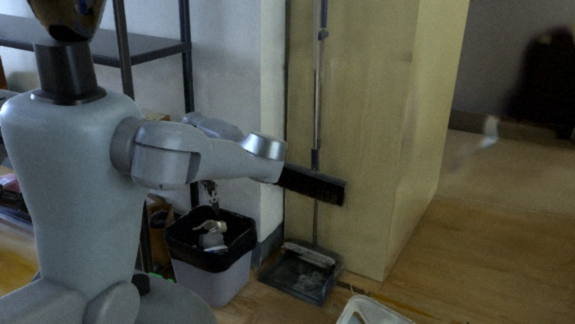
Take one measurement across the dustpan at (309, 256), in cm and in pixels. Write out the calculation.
True size ≈ 25.1 cm
Edges: (285, 238), (338, 278)
Apparent size = √((338 − 285)² + (278 − 238)²) = 66 px
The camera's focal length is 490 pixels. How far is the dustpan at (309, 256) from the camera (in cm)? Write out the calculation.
Depth = focal length × true size ÷ apparent size = 490 × 25.1 ÷ 66 = 186.3 cm
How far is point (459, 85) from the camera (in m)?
3.016
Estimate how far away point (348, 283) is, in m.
1.753
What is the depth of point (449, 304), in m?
1.668
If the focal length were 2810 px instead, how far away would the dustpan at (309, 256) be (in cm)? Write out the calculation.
Depth = focal length × true size ÷ apparent size = 2810 × 25.1 ÷ 66 = 1068.7 cm
